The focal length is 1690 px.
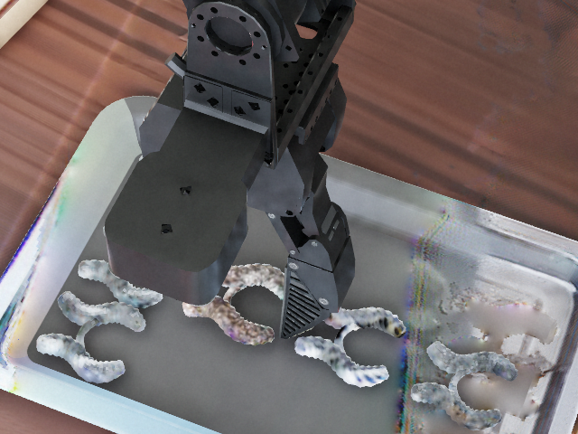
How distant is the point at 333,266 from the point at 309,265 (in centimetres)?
1.2

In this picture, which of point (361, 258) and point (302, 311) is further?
point (361, 258)

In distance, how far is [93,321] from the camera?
889 mm

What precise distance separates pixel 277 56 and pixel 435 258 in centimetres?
28.2

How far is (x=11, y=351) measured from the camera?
878 millimetres

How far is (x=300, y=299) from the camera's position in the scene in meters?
0.854

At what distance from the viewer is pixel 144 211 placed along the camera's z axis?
0.670 metres

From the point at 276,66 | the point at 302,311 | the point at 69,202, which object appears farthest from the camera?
the point at 69,202

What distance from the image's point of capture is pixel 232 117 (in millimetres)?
694

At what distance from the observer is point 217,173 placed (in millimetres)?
681

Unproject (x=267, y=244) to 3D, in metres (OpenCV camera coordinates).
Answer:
(-0.012, 0.015, 0.928)

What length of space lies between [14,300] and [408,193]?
0.731ft

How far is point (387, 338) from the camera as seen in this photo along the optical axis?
0.897 meters

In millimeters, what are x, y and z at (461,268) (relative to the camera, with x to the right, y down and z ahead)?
(95, 28, 924)

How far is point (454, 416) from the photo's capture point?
86.9 centimetres

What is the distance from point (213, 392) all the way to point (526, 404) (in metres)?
0.163

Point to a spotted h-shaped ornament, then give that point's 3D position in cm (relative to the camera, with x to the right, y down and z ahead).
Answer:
[340, 322], at (2.8, 5.6, 89.5)

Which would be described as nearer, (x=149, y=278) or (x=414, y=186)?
(x=149, y=278)
